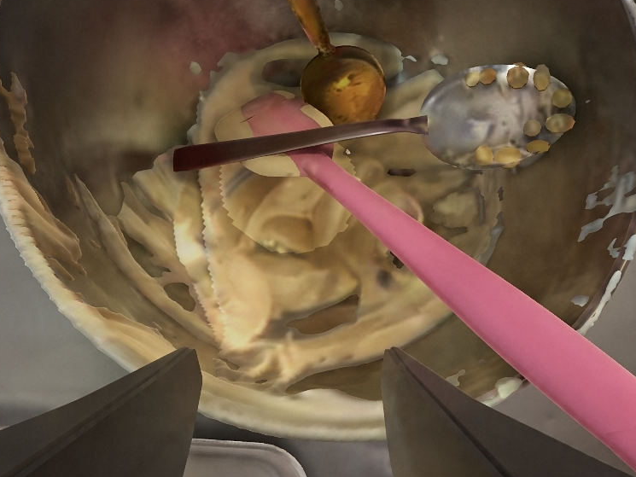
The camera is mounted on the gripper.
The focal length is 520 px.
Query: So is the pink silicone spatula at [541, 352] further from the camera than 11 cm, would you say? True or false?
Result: True
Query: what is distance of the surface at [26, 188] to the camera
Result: 14.8 cm
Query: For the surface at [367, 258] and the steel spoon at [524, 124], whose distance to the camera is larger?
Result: The surface at [367, 258]
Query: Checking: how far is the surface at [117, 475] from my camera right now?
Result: 6.6 cm
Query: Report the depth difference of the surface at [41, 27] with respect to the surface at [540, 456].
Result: 12.6 cm
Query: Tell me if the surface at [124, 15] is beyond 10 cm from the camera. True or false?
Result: True
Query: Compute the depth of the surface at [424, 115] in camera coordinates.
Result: 23.3 cm
